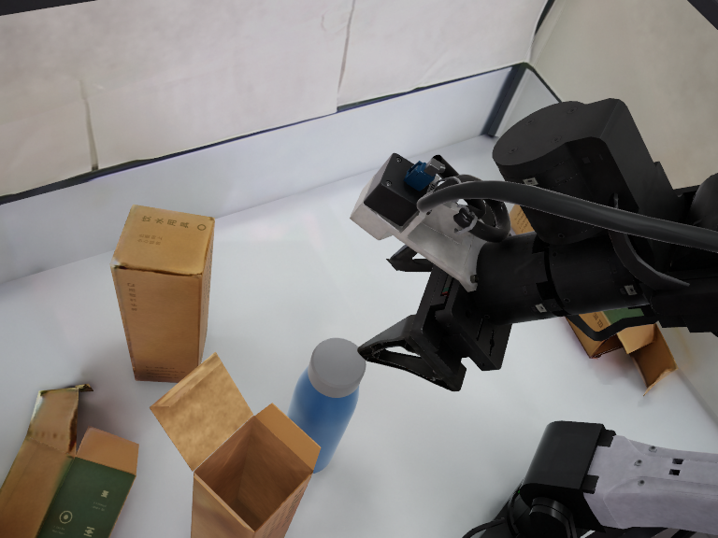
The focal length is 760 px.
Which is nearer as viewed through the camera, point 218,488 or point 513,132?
point 513,132

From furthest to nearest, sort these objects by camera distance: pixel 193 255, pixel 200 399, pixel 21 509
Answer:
pixel 21 509
pixel 193 255
pixel 200 399

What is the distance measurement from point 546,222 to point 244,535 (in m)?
0.30

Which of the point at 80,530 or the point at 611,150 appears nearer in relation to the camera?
the point at 611,150

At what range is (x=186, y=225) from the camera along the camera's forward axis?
2.054 ft

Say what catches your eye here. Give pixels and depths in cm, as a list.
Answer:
- standing brown box [150, 275]: 60.3 cm
- brown cardboard box [250, 502]: 69.0 cm

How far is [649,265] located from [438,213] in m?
0.13

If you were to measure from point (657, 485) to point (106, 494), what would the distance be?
458 millimetres

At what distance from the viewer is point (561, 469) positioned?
2.060 ft

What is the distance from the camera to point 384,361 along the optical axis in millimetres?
542

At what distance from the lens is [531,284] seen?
18.15 inches

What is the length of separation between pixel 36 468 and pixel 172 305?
0.20 meters

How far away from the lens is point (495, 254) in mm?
481

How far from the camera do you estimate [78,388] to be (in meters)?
0.73

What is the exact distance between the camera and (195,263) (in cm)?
60.6

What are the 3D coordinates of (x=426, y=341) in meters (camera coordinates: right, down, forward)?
(0.042, 0.045, 0.474)

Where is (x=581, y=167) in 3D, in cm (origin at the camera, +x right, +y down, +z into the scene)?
(11.7, -5.3, 39.6)

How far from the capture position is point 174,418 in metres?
0.51
